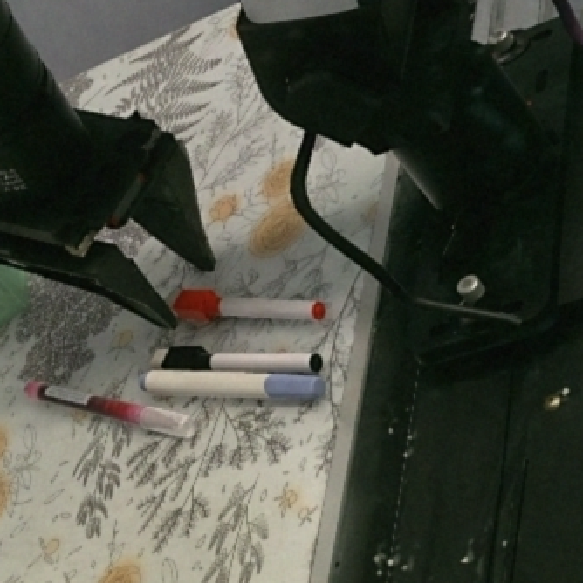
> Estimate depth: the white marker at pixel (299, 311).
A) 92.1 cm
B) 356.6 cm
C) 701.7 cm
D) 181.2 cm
A
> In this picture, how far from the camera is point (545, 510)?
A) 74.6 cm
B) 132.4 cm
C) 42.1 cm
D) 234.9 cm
A
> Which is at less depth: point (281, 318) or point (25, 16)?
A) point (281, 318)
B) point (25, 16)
A
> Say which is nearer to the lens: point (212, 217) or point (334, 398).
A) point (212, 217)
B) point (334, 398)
B
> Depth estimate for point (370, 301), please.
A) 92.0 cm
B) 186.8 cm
A
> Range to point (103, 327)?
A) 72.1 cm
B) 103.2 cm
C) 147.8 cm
B
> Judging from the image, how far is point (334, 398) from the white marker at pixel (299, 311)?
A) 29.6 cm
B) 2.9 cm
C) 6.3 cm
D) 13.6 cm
C
